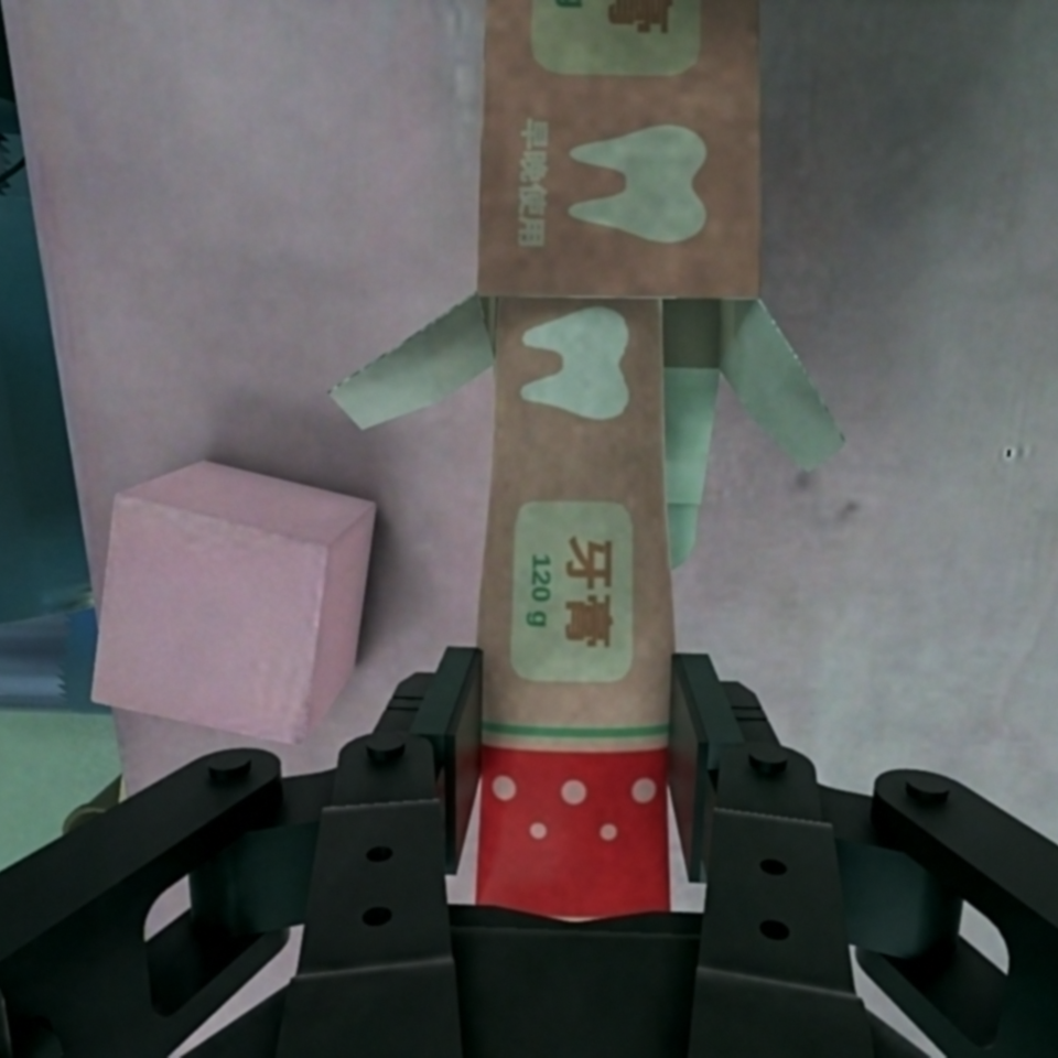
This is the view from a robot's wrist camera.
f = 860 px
For a two-finger grasp, how wide is the pink cube block?
Answer: about 3.5 inches
